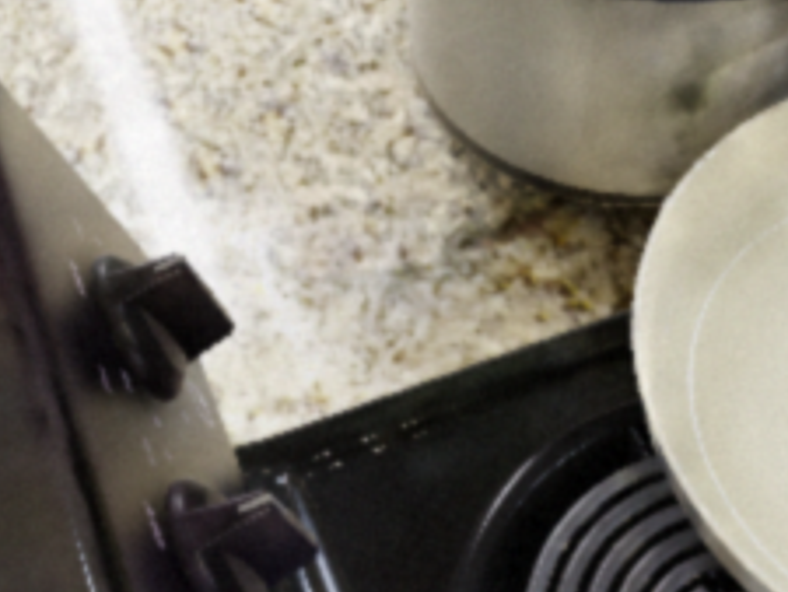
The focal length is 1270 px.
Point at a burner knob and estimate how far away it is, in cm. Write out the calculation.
Pixel: (162, 313)
Edge pixels: (109, 252), (195, 360)
Span in the image = sqrt((195 - 109)^2 + (360 - 252)^2) = 138 px
True span: about 4.0 cm
Distance from the camera = focal length * true span / span in the image = 1270 * 4.0 / 138 = 36.8 cm
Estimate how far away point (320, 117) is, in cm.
73.0
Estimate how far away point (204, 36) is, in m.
0.77
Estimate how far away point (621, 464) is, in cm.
56.7
